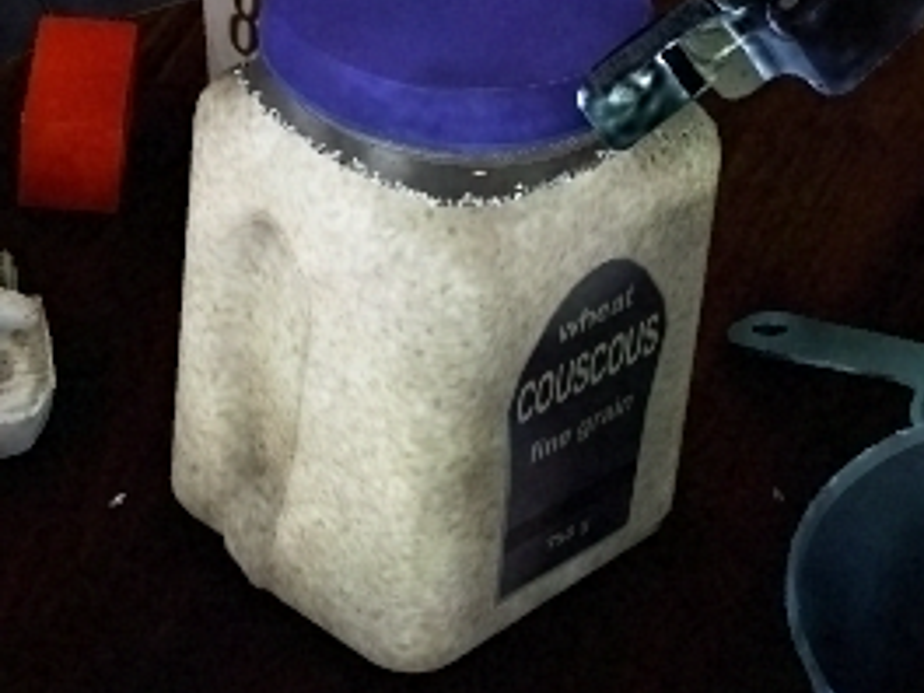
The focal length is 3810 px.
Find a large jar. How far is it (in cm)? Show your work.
Pixel: (526, 337)
Edges: (178, 342), (685, 403)
Apparent span = sqrt((685 - 178)^2 + (403 - 342)^2) = 511 px
True span ≈ 12.7 cm
Distance from the camera = focal length * true span / apparent span = 3810 * 12.7 / 511 = 94.7 cm
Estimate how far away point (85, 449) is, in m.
0.984
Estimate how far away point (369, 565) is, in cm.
91.1
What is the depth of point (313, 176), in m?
0.881
